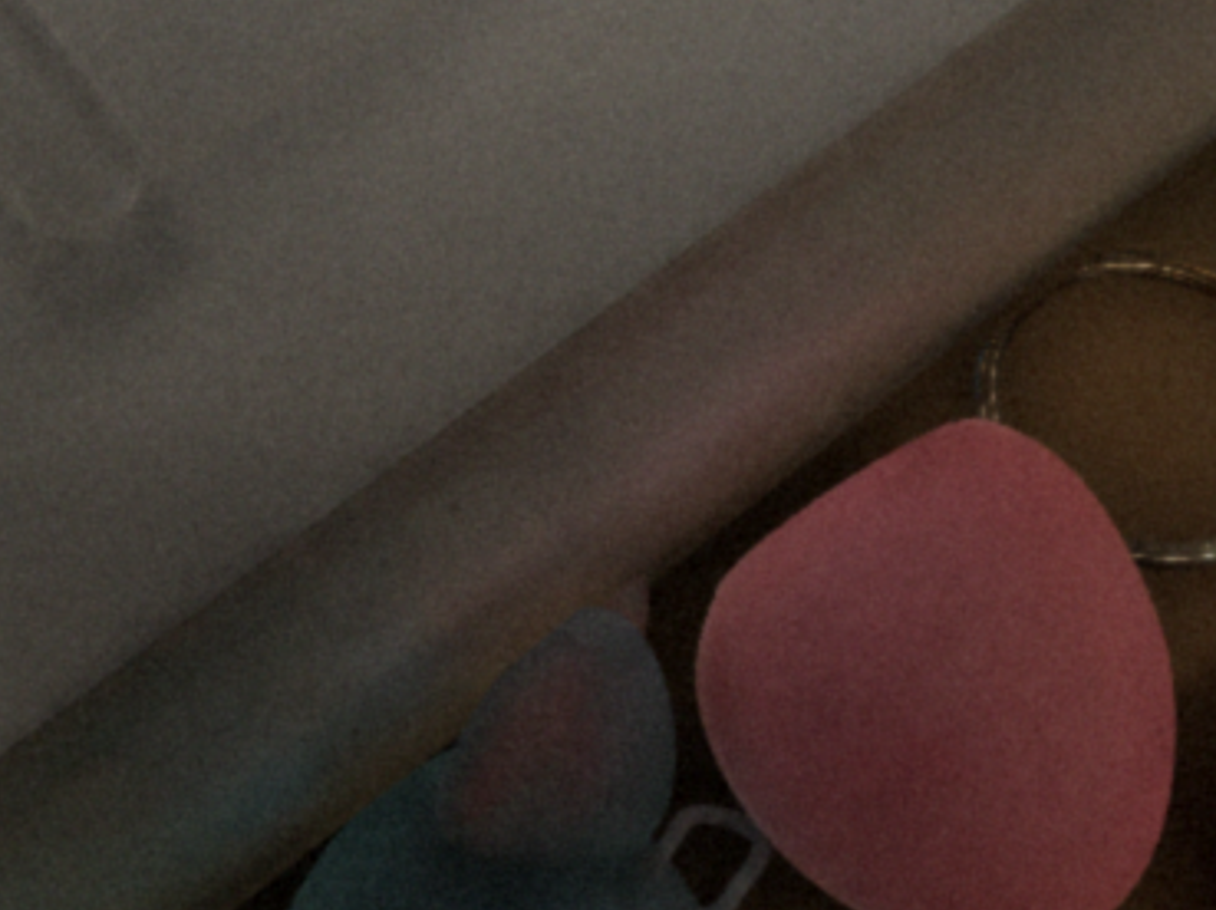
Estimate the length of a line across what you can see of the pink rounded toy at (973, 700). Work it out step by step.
True size: about 3.7 cm
Edge pixels: (768, 838), (1144, 587)
Size in the image = sqrt((1144 - 768)^2 + (838 - 587)^2) = 452 px
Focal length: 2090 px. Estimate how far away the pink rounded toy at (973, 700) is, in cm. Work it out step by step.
Depth = focal length * true size / size in the image = 2090 * 3.7 / 452 = 17.1 cm
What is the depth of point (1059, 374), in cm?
21.6
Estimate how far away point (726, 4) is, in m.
0.12
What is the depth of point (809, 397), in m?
0.19
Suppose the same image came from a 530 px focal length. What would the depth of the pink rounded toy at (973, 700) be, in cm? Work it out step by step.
Depth = focal length * true size / size in the image = 530 * 3.7 / 452 = 4.3 cm
